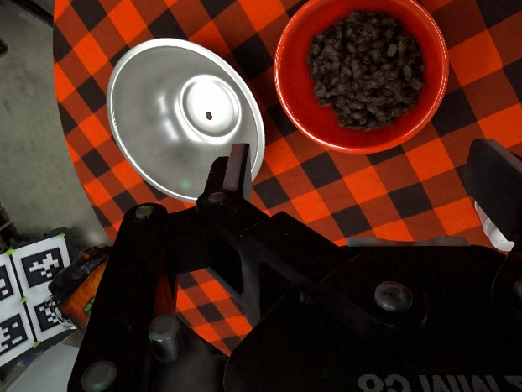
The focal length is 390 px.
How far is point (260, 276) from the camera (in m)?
0.093
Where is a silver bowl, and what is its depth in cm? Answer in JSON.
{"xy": [159, 80], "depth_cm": 48.7}
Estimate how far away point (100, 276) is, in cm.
175.4
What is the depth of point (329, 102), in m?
0.414
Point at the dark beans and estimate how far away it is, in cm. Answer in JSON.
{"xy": [336, 43], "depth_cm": 39.3}
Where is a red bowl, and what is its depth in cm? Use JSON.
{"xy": [336, 1], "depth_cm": 36.6}
